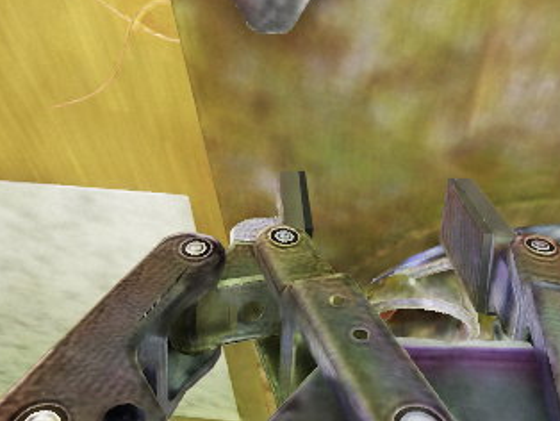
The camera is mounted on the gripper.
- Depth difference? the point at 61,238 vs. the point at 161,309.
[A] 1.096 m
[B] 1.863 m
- [B] 1.863 m
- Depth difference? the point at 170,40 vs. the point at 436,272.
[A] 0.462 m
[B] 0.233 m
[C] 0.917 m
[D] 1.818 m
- [C] 0.917 m
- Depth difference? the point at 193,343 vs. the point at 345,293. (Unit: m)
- 0.024 m.
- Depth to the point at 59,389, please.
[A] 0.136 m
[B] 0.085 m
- [B] 0.085 m
